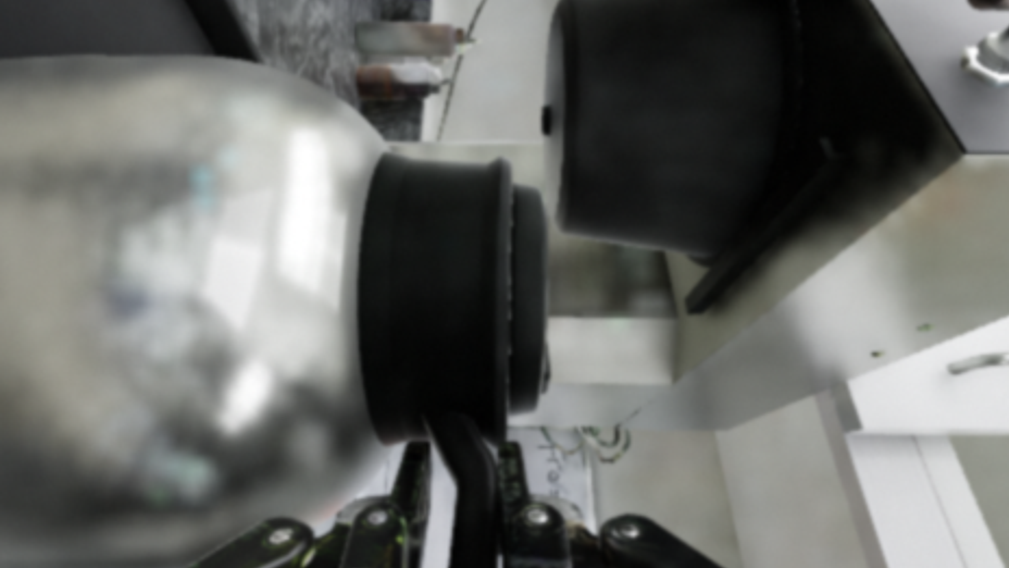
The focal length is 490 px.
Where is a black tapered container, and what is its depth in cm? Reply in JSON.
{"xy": [666, 96], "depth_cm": 20.3}
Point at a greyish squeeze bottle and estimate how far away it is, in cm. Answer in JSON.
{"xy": [451, 38], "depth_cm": 80.2}
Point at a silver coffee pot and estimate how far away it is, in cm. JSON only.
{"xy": [7, 360], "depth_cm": 9.7}
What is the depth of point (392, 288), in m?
0.130
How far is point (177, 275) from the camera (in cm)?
10.2
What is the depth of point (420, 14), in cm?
99.5
